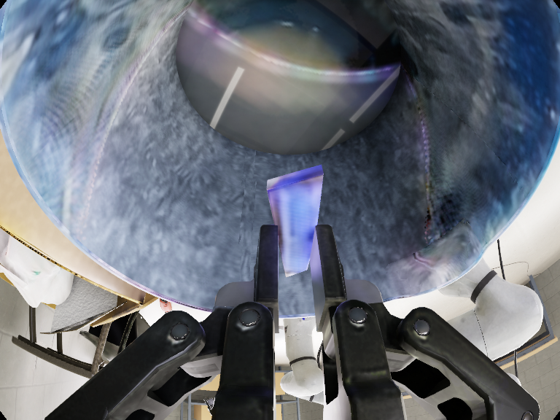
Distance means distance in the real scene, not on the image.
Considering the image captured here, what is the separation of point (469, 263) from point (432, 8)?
0.621 ft

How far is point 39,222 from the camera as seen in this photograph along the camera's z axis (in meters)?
0.152

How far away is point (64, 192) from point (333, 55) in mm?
234

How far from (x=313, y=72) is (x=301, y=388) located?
0.875m

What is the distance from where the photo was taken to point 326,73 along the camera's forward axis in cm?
20.2

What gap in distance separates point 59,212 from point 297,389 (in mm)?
880

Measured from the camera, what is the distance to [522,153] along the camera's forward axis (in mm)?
84

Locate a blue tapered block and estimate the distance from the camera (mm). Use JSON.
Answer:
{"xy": [294, 197], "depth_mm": 82}

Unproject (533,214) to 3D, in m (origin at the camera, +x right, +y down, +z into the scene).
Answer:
(1.143, 0.021, 0.630)

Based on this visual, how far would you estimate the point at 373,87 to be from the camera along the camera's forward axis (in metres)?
0.212

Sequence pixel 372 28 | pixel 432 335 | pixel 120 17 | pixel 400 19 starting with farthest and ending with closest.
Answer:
pixel 372 28, pixel 400 19, pixel 120 17, pixel 432 335

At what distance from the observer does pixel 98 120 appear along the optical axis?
100mm

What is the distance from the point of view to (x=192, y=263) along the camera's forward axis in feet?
0.559

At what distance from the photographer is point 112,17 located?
67 mm

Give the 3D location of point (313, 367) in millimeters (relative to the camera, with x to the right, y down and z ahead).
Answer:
(117, 559, 707)

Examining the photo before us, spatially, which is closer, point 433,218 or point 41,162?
point 41,162

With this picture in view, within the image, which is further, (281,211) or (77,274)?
(77,274)

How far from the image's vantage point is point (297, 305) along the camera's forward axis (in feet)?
0.612
